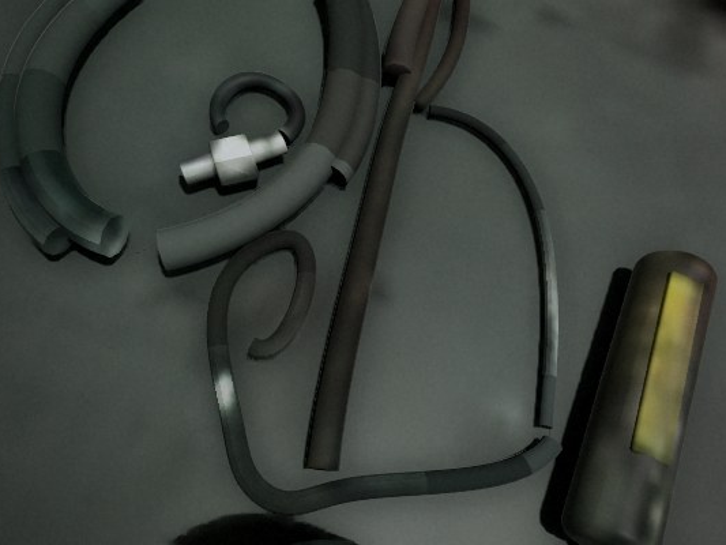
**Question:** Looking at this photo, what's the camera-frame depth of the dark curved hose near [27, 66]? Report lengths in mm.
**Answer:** I'd estimate 177 millimetres.

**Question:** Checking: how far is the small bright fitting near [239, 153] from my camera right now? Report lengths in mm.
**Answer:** It's about 172 millimetres away.

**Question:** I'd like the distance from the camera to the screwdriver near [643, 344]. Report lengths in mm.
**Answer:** 156 millimetres or so.

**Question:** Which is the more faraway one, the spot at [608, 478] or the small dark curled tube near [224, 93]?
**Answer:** Farther: the small dark curled tube near [224, 93]

